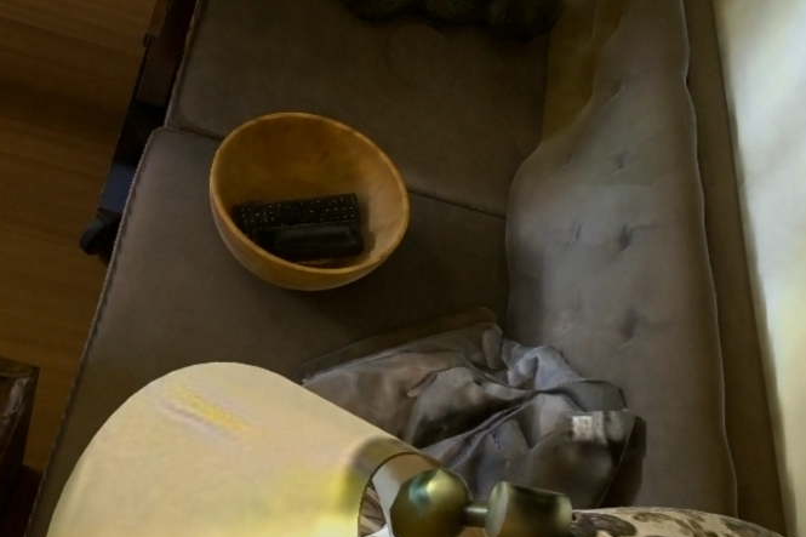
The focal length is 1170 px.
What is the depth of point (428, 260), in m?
1.803
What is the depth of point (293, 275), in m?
1.543
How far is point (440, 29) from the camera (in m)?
2.110
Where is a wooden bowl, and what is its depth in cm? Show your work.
Location: (287, 167)
Opposite edges: (210, 201), (408, 201)
Apparent span = 408 − 210 = 198 px
True span ≈ 28.1 cm
Distance from the camera = focal length × true span / apparent span = 1170 × 28.1 / 198 = 166.0 cm
